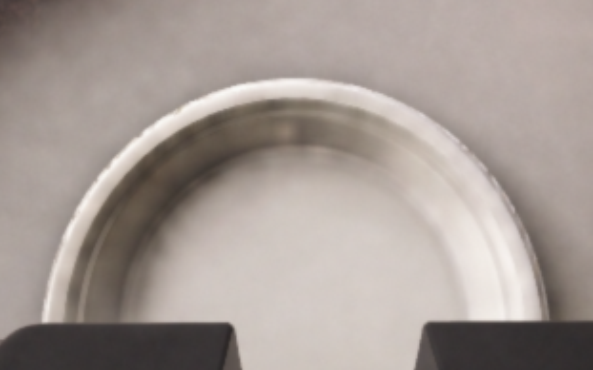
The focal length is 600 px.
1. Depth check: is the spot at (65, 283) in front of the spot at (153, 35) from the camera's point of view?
Yes
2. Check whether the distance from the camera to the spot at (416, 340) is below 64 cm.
Yes
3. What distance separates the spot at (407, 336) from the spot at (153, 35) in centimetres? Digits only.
20
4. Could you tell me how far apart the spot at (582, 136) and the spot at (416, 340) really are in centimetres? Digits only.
13
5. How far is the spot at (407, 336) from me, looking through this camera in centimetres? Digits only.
28
